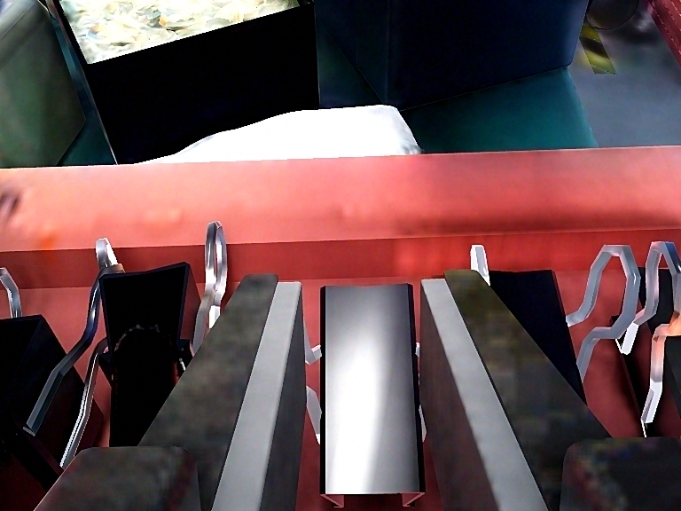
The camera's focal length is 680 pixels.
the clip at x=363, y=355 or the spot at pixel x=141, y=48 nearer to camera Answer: the clip at x=363, y=355
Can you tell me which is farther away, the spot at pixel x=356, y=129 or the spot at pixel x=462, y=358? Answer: the spot at pixel x=356, y=129
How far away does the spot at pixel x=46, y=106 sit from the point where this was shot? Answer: 28.9 centimeters
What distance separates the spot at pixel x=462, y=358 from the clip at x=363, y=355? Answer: 4.3 centimeters
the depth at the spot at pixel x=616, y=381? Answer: 13.3 centimeters
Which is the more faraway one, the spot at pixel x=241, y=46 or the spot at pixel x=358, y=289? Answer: the spot at pixel x=241, y=46
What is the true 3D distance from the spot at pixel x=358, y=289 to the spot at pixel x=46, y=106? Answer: 23.2 centimeters
